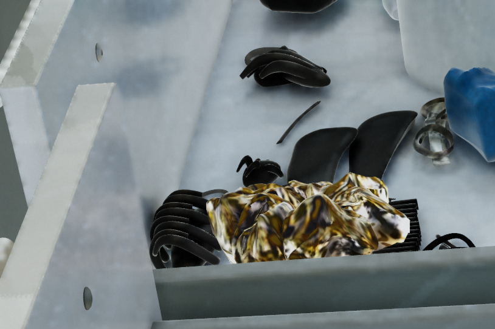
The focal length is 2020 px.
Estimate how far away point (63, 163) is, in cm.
84.7
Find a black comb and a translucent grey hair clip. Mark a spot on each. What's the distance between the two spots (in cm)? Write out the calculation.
Black comb: at (327, 147), depth: about 119.6 cm
Translucent grey hair clip: at (433, 117), depth: about 120.7 cm
Offset in the image plane: about 6.6 cm
Depth offset = 120.7 - 119.6 = 1.1 cm
Straight-line distance = sqrt(offset in the image plane^2 + depth offset^2) = sqrt(6.6^2 + 1.1^2) = 6.7 cm
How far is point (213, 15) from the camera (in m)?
1.340
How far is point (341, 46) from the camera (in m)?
1.330
